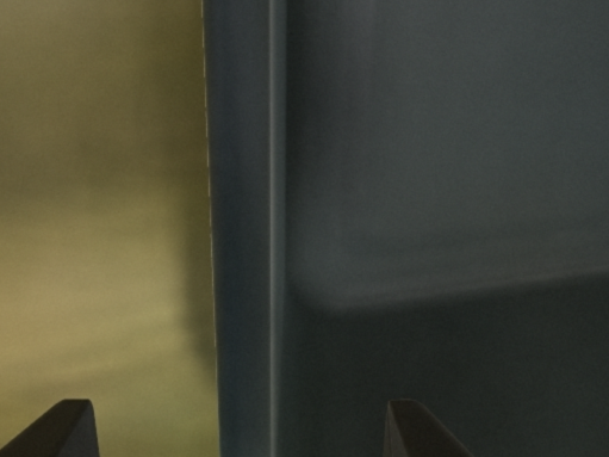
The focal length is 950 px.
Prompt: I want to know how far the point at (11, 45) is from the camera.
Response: ~148 millimetres

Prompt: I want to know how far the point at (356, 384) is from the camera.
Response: ~176 millimetres

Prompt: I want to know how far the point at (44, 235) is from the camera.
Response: ~166 millimetres

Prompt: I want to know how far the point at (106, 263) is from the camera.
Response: ~172 millimetres

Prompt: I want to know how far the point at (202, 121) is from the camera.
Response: ~163 millimetres

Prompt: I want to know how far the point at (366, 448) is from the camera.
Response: ~167 millimetres

